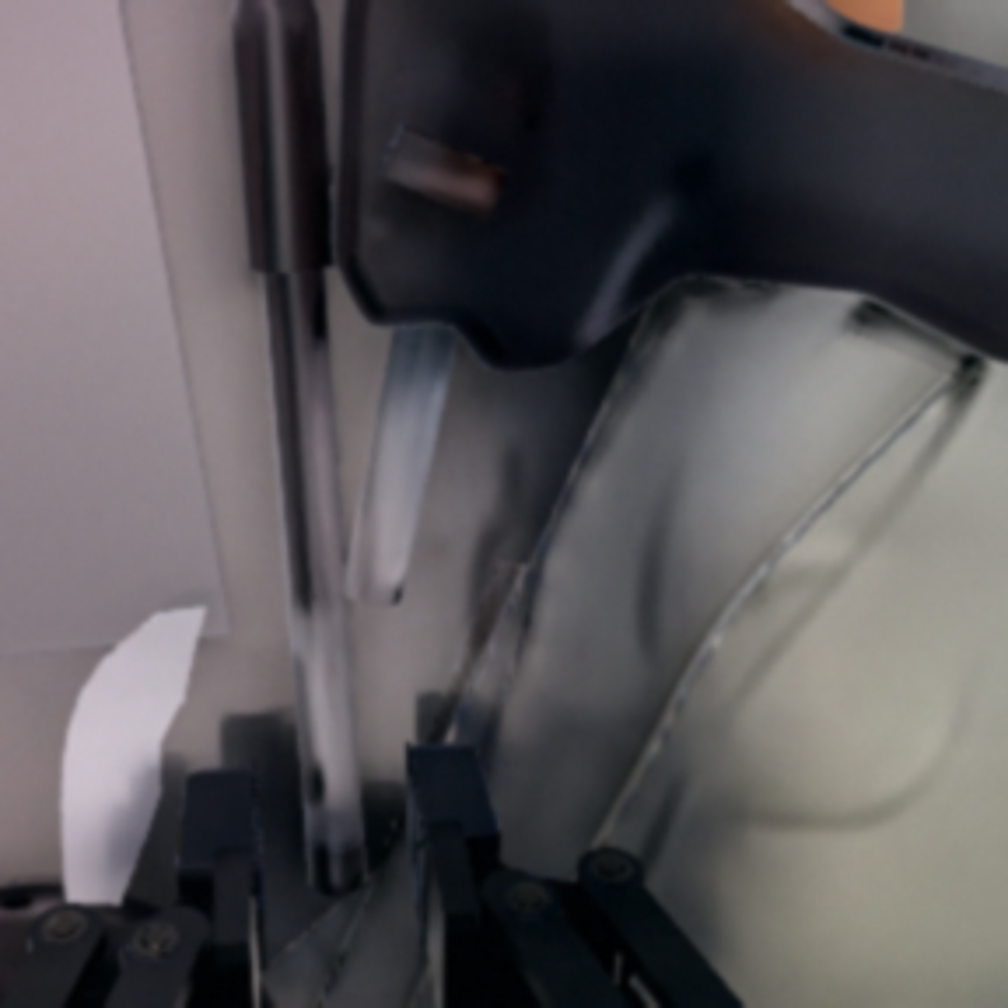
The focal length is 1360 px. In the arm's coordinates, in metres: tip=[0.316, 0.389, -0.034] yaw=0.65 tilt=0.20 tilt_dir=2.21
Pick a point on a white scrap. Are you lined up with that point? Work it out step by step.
White scrap: pixel (110, 750)
Where the gripper would land: (329, 760)
Offset right in the picture ≈ -0.029 m
Offset up in the picture ≈ 0.001 m
Picture right, in the arm's axes = (cos(yaw), sin(yaw)) = (cos(0.65), sin(0.65)) = (0.796, 0.605)
Picture up, in the arm's axes = (-sin(yaw), cos(yaw)) = (-0.605, 0.796)
Move = offset right × picture right + offset up × picture up = -0.029 × (0.796, 0.605) + 0.001 × (-0.605, 0.796) = (-0.024, -0.017) m
New position = tip + move = (0.316, 0.389) + (-0.024, -0.017) = (0.292, 0.372) m
Distance to move = √((-0.024)² + (-0.017)²) = 0.029 m
Lined up (within 0.02 m)? 0.029 ≥ 0.02, so no
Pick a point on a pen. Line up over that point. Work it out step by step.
Pen: pixel (288, 155)
Where the gripper would land: (329, 760)
Offset right in the picture ≈ -0.001 m
Offset up in the picture ≈ 0.078 m
Picture right, in the arm's axes = (cos(yaw), sin(yaw)) = (cos(0.65), sin(0.65)) = (0.796, 0.605)
Picture up, in the arm's axes = (-sin(yaw), cos(yaw)) = (-0.605, 0.796)
Move = offset right × picture right + offset up × picture up = -0.001 × (0.796, 0.605) + 0.078 × (-0.605, 0.796) = (-0.048, 0.061) m
New position = tip + move = (0.316, 0.389) + (-0.048, 0.061) = (0.268, 0.450) m
Distance to move = √((-0.048)² + 0.061²) = 0.078 m
Lined up to begin with (within 0.02 m)? 0.078 ≥ 0.02, so no
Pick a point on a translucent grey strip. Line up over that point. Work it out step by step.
Translucent grey strip: pixel (29, 257)
Where the gripper would land: (329, 760)
Offset right in the picture ≈ -0.032 m
Offset up in the picture ≈ 0.067 m
Picture right, in the arm's axes = (cos(yaw), sin(yaw)) = (cos(0.65), sin(0.65)) = (0.796, 0.605)
Picture up, in the arm's axes = (-sin(yaw), cos(yaw)) = (-0.605, 0.796)
Move = offset right × picture right + offset up × picture up = -0.032 × (0.796, 0.605) + 0.067 × (-0.605, 0.796) = (-0.066, 0.034) m
New position = tip + move = (0.316, 0.389) + (-0.066, 0.034) = (0.250, 0.423) m
Distance to move = √((-0.066)² + 0.034²) = 0.074 m
Lined up to begin with (within 0.02 m)? 0.074 ≥ 0.02, so no
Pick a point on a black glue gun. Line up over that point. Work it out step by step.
Black glue gun: pixel (491, 162)
Where the gripper would land: (329, 760)
Offset right in the picture ≈ 0.022 m
Offset up in the picture ≈ 0.077 m
Picture right, in the arm's axes = (cos(yaw), sin(yaw)) = (cos(0.65), sin(0.65)) = (0.796, 0.605)
Picture up, in the arm's axes = (-sin(yaw), cos(yaw)) = (-0.605, 0.796)
Move = offset right × picture right + offset up × picture up = 0.022 × (0.796, 0.605) + 0.077 × (-0.605, 0.796) = (-0.029, 0.075) m
New position = tip + move = (0.316, 0.389) + (-0.029, 0.075) = (0.287, 0.464) m
Distance to move = √((-0.029)² + 0.075²) = 0.080 m
Lined up to begin with (within 0.02 m)? 0.080 ≥ 0.02, so no
